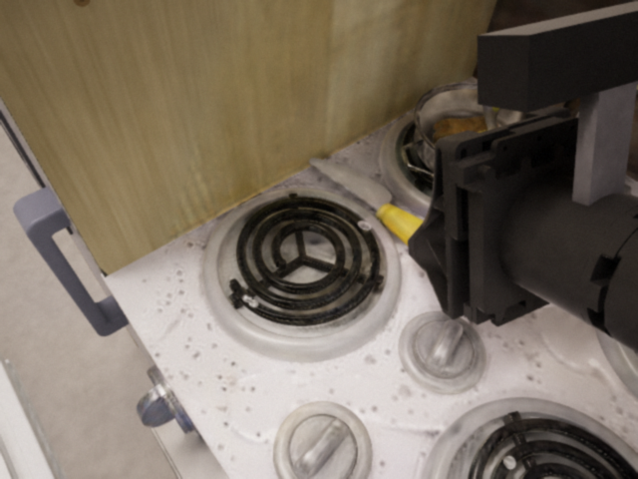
What's the 3D distance the panel knob at <157, 414> to the knife at <360, 185>?
a. 16.2 in b. 8.6 in
Answer: b
between the panel knob at <157, 414> and the stove knob at <453, 359> which is further from camera
a. the panel knob b. the stove knob
Answer: a
I'd like to know the distance between the stove knob at <453, 359> and point <501, 63>.
a. 7.1 in b. 14.9 in
Answer: a
How far from point <172, 348> is point <213, 343>?
Answer: 1.0 in
Tell me how far it is between point <560, 48> and point <215, 428>.
a. 4.3 in b. 2.9 in c. 6.5 in d. 9.7 in
Answer: d
What distance separates the knife at <360, 185> from the camera?
a. 14.9 in b. 22.6 in
Answer: a
Could you tell me how far apart point <626, 332> and point <506, 122> really are?
a. 90.6 in b. 21.2 in c. 43.8 in d. 10.2 in
Answer: d
Tell me how far into the scene point <215, 428> sits, measured from the camera.
a. 5.5 in b. 21.3 in c. 10.9 in d. 41.8 in
Answer: c
